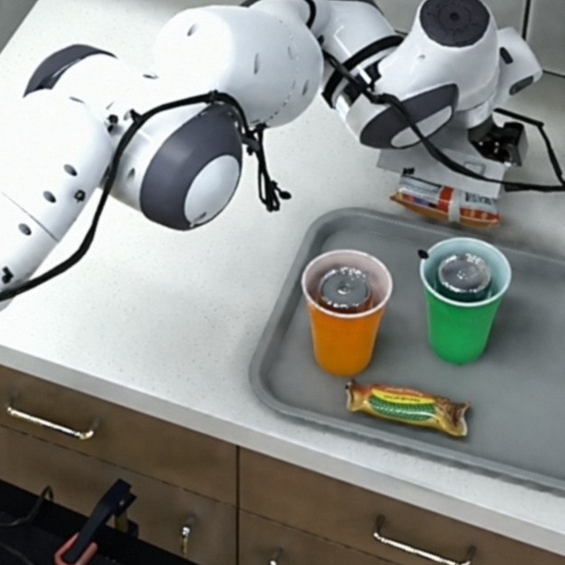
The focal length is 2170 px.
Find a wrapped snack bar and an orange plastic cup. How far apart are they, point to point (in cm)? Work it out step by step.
Wrapped snack bar: pixel (447, 410), depth ≈ 222.9 cm
Orange plastic cup: pixel (340, 344), depth ≈ 224.4 cm
Offset in the image plane ≈ 12.7 cm
Depth offset = 224.4 - 222.9 = 1.5 cm
Distance = √(offset in the image plane² + depth offset²) = √(12.7² + 1.5²) = 12.8 cm
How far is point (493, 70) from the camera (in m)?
2.214
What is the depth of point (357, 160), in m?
2.511
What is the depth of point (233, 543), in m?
2.486
